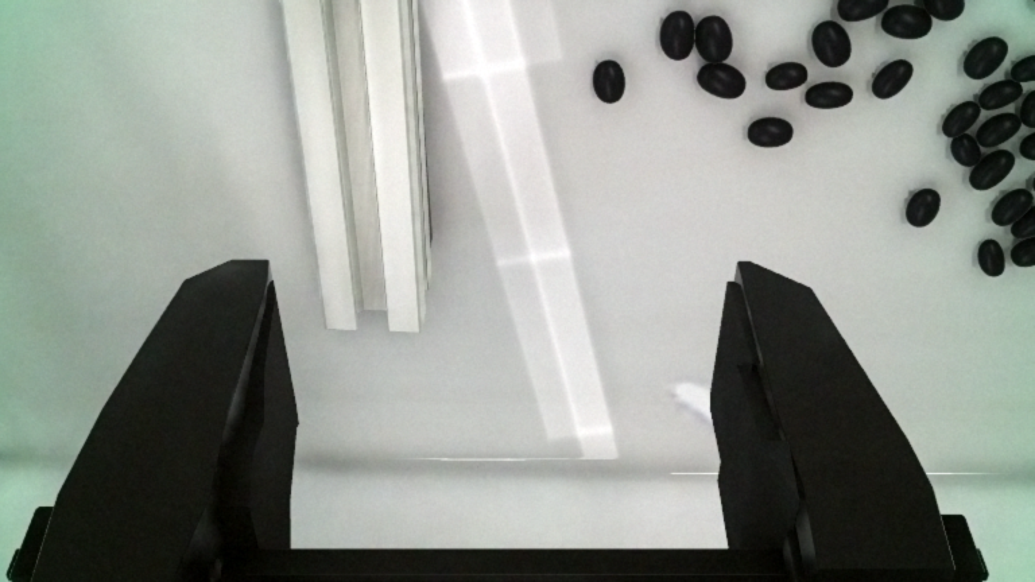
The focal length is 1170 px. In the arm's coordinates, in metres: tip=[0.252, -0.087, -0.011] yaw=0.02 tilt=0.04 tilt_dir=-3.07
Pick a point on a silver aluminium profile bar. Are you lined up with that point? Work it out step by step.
Silver aluminium profile bar: at (352, 177)
Spot straight below the gripper: (526, 19)
Gap right in the image: about -0.031 m
Gap up in the image: about -0.023 m
Image right, in the arm's axes = (cos(yaw), sin(yaw)) = (cos(0.02), sin(0.02)) = (1.000, 0.020)
Image up, in the arm's axes = (-sin(yaw), cos(yaw)) = (-0.020, 1.000)
Move = gap right * image right + gap up * image up = -0.031 * (1.000, 0.020) + (-0.023) * (-0.020, 1.000) = (-0.031, -0.024) m
Target = tip + move = (0.252, -0.087) + (-0.031, -0.024) = (0.221, -0.111) m
Length of the move = sqrt((-0.031)^2 + (-0.024)^2) = 0.039 m
Lined up (within 0.02 m)? 0.039 >= 0.02, so no
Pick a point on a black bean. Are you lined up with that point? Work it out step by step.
Black bean: at (1019, 200)
Spot straight below the gripper: (526, 19)
Gap right in the image: about 0.097 m
Gap up in the image: about -0.035 m
Image right, in the arm's axes = (cos(yaw), sin(yaw)) = (cos(0.02), sin(0.02)) = (1.000, 0.020)
Image up, in the arm's axes = (-sin(yaw), cos(yaw)) = (-0.020, 1.000)
Move = gap right * image right + gap up * image up = 0.097 * (1.000, 0.020) + (-0.035) * (-0.020, 1.000) = (0.098, -0.033) m
Target = tip + move = (0.252, -0.087) + (0.098, -0.033) = (0.350, -0.120) m
Length of the move = sqrt(0.098^2 + (-0.033)^2) = 0.103 m
Lined up (within 0.02 m)? 0.103 >= 0.02, so no
